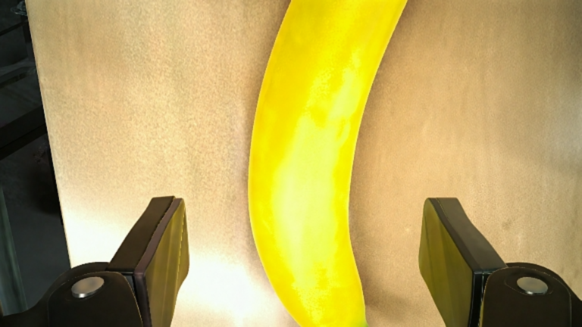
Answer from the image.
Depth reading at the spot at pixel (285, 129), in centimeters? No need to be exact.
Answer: I'd say 16cm.
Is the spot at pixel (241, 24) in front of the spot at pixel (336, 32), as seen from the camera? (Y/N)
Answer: N
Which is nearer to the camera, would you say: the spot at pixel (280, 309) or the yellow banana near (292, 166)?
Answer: Looks like the yellow banana near (292, 166).
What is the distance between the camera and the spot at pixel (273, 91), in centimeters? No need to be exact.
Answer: Somewhere near 16cm.
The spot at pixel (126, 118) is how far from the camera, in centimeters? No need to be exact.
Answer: That's 19cm.
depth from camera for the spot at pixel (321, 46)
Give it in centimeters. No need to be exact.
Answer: It's about 15cm away.
